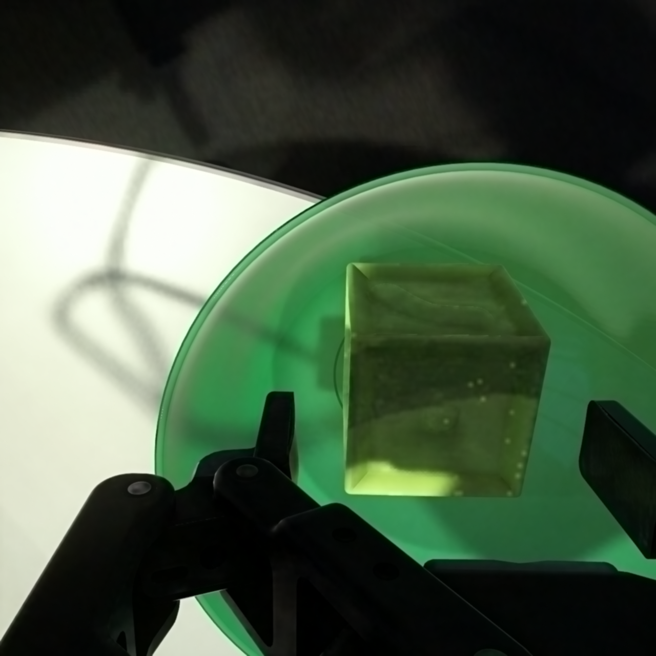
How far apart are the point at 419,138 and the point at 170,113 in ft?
1.23

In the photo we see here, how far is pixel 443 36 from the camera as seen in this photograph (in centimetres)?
89.6

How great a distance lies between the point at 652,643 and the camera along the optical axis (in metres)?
0.08

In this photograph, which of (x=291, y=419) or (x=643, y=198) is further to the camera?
(x=643, y=198)

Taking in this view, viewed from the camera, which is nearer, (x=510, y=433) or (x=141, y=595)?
(x=141, y=595)

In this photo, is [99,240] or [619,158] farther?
[619,158]

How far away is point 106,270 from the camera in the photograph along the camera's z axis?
22.3 cm

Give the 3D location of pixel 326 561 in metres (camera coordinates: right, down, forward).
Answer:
(0.000, 0.032, 0.083)

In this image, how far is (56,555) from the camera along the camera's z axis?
9.0 cm

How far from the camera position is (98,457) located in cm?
24.0

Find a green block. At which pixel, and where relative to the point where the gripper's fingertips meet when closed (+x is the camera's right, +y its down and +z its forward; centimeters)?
[473,394], offset (1.2, -0.4, 0.3)

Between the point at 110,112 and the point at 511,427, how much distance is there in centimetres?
89.3

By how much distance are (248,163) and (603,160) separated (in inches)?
21.47

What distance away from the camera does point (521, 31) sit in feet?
2.94

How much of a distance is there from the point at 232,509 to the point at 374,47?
910 mm

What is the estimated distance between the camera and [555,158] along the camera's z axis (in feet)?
3.09

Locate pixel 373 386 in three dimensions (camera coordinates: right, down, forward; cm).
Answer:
(1.3, 1.6, 17.1)

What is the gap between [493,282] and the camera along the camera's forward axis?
0.654ft
